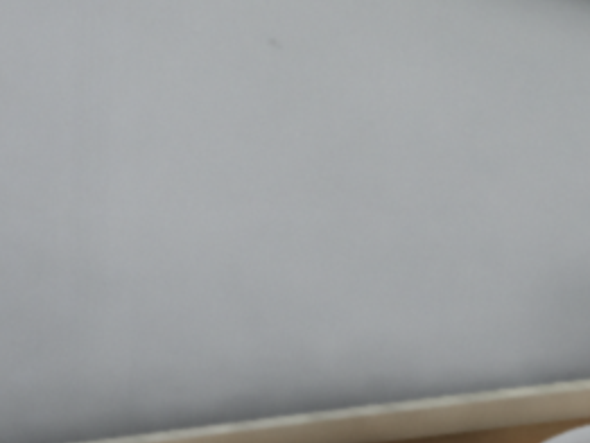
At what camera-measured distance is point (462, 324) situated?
15.87 inches

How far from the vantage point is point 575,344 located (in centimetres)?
39.7

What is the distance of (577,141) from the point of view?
0.418 meters

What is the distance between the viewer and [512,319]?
402 mm

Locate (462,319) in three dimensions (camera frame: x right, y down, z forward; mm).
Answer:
(45, 27, 403)

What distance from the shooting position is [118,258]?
1.382ft

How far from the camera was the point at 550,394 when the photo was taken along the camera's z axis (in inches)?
14.51

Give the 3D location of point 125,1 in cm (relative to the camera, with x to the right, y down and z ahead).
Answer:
(-5.0, -6.5, 44.9)

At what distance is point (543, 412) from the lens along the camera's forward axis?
0.380 m

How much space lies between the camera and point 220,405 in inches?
15.86

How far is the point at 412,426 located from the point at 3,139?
0.149 meters

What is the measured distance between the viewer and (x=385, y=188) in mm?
419

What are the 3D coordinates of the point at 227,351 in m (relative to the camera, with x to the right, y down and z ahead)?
(-0.018, 0.035, 0.408)
